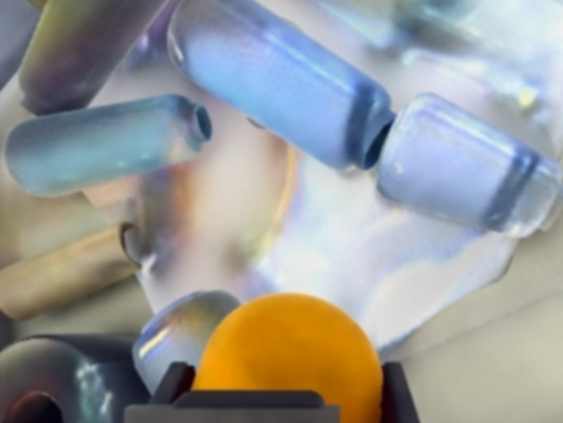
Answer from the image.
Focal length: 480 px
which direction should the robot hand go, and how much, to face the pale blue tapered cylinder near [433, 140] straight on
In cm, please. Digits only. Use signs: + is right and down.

6, -7

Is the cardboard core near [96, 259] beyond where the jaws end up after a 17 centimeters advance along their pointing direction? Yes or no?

No.

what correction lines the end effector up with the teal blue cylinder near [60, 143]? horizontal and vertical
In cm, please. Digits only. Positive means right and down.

-13, -6

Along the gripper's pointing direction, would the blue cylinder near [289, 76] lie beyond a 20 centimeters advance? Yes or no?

No.

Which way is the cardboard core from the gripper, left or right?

left

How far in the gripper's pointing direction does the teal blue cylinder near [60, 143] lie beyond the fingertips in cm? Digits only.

13

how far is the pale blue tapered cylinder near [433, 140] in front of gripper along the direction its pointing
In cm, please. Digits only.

7

